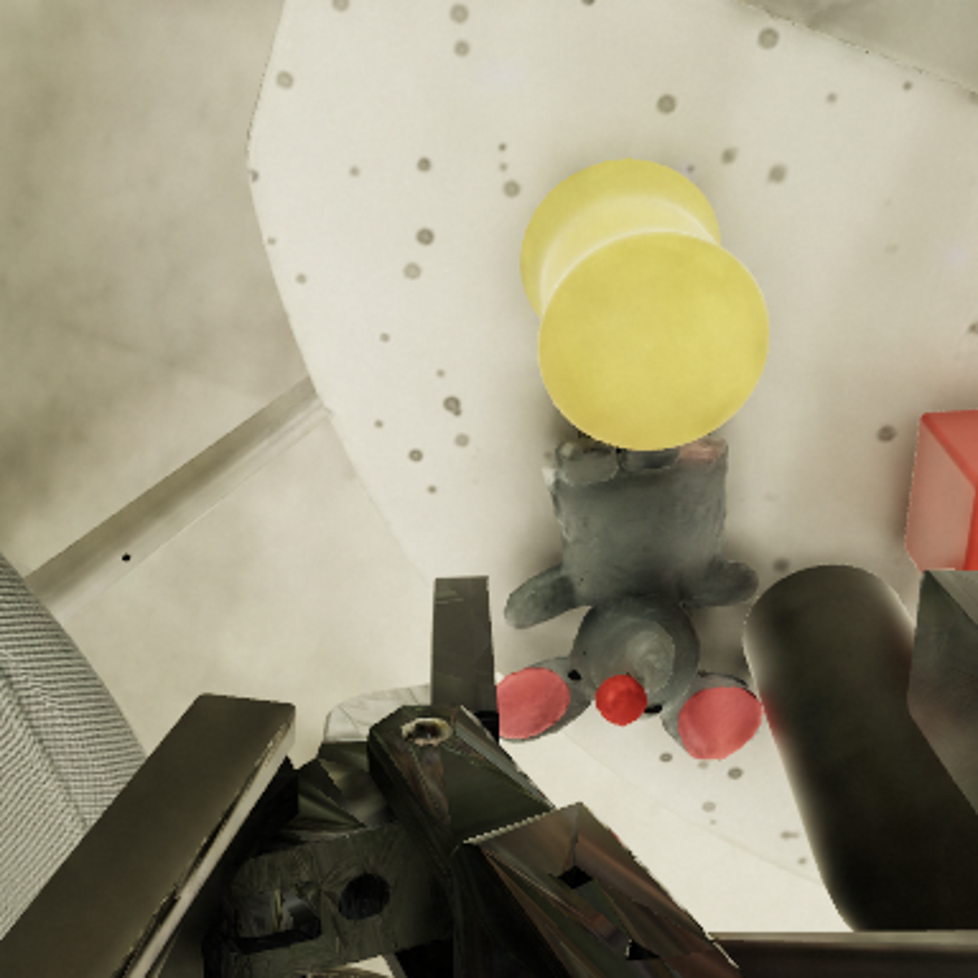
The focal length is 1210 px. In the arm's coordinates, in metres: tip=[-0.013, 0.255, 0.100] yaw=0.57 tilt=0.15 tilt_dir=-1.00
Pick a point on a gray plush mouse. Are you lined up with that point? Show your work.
Gray plush mouse: at (650, 551)
Going straight down, the gripper lands at: (646, 468)
Offset right in the picture ≈ 0.002 m
Offset up in the picture ≈ -0.020 m
Picture right, in the arm's axes = (cos(yaw), sin(yaw)) = (cos(0.57), sin(0.57)) = (0.842, 0.540)
Picture up, in the arm's axes = (-sin(yaw), cos(yaw)) = (-0.540, 0.842)
Move = offset right × picture right + offset up × picture up = 0.002 × (0.842, 0.540) + (-0.020) × (-0.540, 0.842) = (0.012, -0.016) m
New position = tip + move = (-0.013, 0.255) + (0.012, -0.016) = (-0.001, 0.239) m
Length of the move = √(0.012² + (-0.016)²) = 0.02000 m
Lined up (within 0.02 m)? 0.02000 ≥ 0.02, so no
